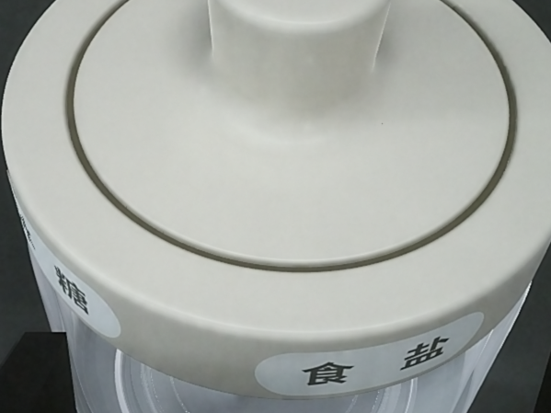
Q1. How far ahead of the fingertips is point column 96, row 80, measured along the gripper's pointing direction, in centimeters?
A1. 1.7 cm

